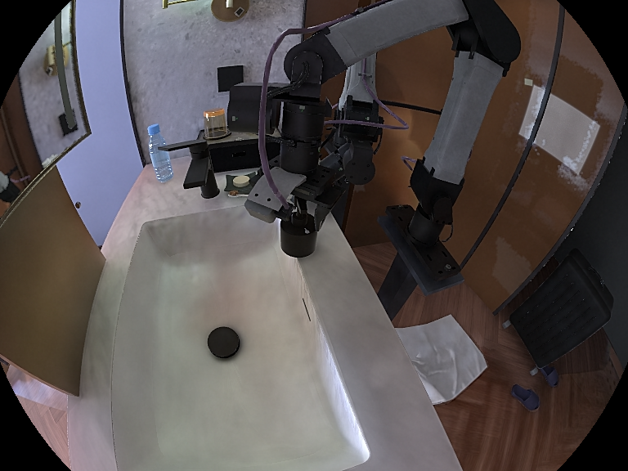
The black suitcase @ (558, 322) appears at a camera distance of 71.3 cm.
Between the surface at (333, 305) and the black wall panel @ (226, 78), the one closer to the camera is the surface at (333, 305).
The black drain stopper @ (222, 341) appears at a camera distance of 40.3 cm.
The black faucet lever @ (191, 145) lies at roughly 39.7 cm from the camera.
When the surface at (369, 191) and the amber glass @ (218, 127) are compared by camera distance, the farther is the surface at (369, 191).
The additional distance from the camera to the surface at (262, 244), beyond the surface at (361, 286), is 20.2 cm.
